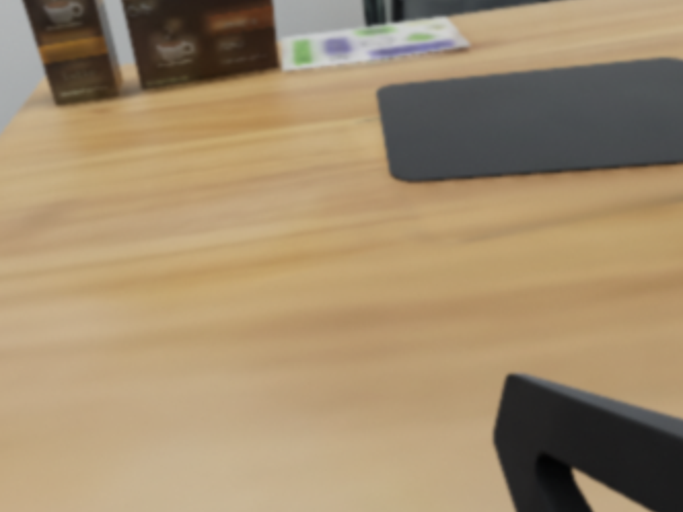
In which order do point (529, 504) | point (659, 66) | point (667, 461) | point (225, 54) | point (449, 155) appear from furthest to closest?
point (225, 54)
point (659, 66)
point (449, 155)
point (529, 504)
point (667, 461)

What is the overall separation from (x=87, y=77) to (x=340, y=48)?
286 millimetres

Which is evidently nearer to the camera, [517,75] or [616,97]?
[616,97]

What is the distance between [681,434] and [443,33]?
727 millimetres

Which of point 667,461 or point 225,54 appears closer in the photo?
point 667,461

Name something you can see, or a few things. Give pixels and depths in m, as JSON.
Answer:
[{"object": "white sticker sheet", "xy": [350, 50], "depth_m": 0.724}, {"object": "brown carton", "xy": [180, 54], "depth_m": 0.675}]

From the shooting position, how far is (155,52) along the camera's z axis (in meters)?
0.667

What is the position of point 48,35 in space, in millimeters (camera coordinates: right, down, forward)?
(-309, -232, 625)

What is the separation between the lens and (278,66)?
27.84 inches

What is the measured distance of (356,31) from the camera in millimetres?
783

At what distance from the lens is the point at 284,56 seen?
728 mm

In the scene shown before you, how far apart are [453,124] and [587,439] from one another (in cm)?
46.4

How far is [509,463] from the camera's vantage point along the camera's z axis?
0.108 m

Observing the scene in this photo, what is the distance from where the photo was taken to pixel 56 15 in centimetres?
61.7

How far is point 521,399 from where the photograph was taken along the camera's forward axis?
0.342 ft

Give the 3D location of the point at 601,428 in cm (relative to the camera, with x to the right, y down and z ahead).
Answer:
(3.2, 2.2, 8.4)

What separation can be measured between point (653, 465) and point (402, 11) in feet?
3.872

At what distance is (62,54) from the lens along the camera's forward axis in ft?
2.090
